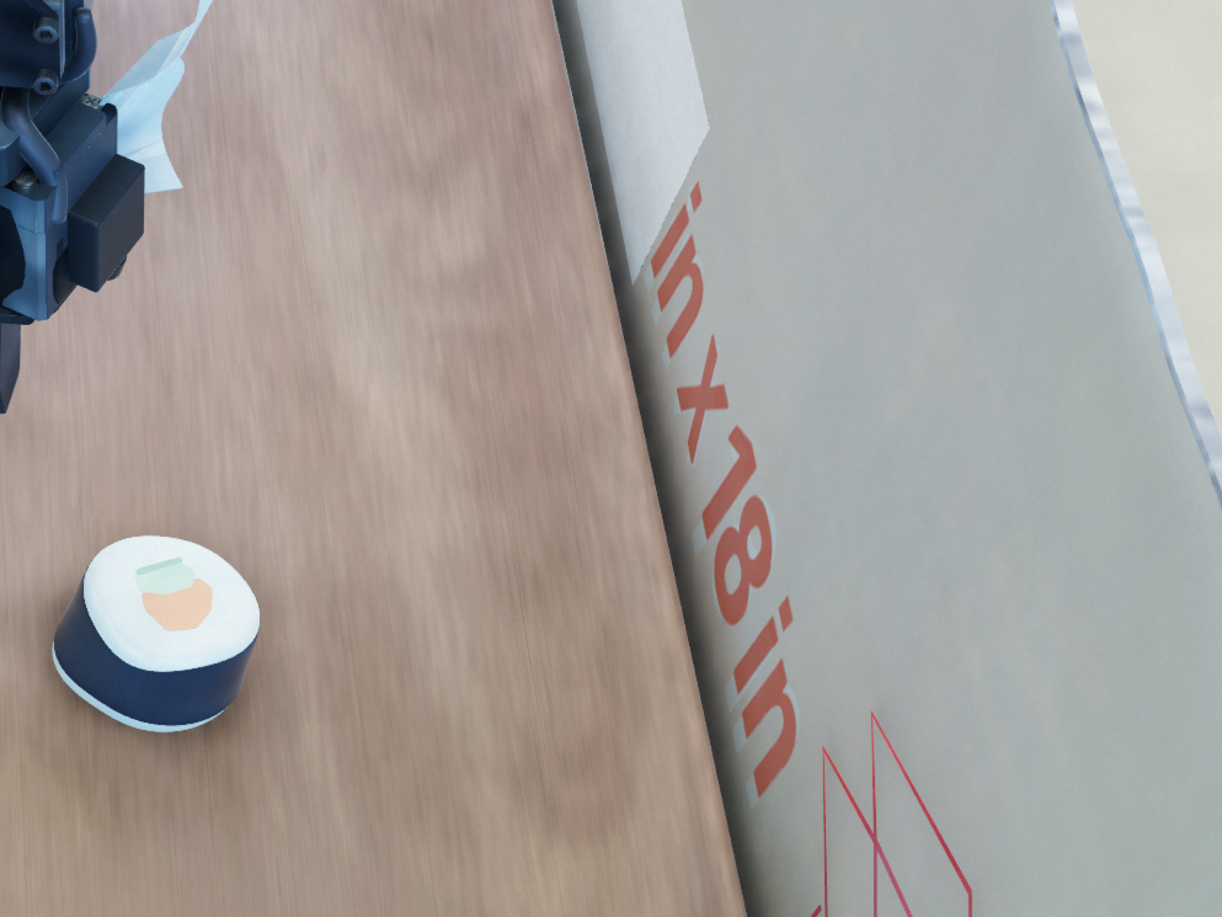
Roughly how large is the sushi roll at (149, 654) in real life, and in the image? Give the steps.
True size ≈ 4.0 cm
Opposite edges: (117, 719), (203, 547)
Apparent size = √((203 - 117)² + (719 - 547)²) = 192 px
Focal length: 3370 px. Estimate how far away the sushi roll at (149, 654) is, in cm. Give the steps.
Depth = focal length · true size / apparent size = 3370 · 4.0 / 192 = 70.2 cm
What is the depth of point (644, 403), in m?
0.782
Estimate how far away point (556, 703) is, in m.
0.696
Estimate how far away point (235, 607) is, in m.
0.672
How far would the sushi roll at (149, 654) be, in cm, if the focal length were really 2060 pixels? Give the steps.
Depth = focal length · true size / apparent size = 2060 · 4.0 / 192 = 42.9 cm
